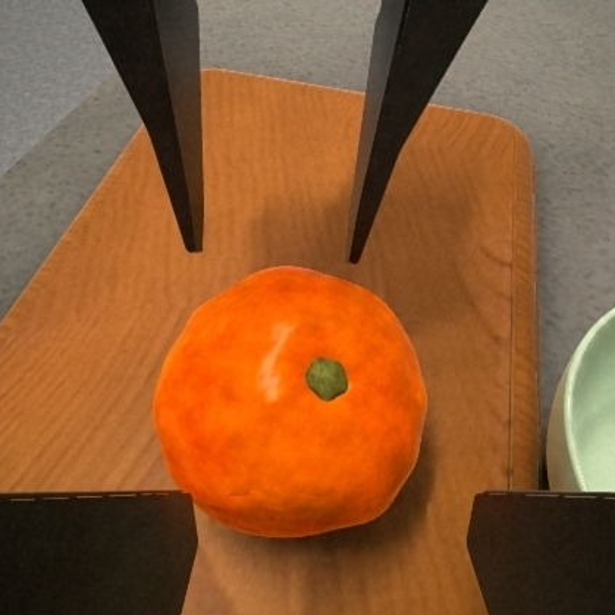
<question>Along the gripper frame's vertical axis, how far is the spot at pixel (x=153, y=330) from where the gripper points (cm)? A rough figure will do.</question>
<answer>3cm down.</answer>
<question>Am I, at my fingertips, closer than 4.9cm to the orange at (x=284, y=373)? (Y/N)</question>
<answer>Y.</answer>
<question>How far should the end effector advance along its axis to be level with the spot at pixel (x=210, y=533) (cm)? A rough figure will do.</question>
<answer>6cm.</answer>
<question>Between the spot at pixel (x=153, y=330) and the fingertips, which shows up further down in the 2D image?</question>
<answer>The fingertips.</answer>
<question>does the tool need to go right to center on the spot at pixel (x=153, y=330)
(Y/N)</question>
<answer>N.</answer>
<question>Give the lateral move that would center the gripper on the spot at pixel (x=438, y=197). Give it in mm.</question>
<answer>59mm to the right.</answer>
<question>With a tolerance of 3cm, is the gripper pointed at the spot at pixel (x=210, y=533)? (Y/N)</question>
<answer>N.</answer>
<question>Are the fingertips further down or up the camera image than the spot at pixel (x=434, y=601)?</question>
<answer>Up.</answer>
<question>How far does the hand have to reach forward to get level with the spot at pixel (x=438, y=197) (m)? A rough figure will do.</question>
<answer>0.21m.</answer>
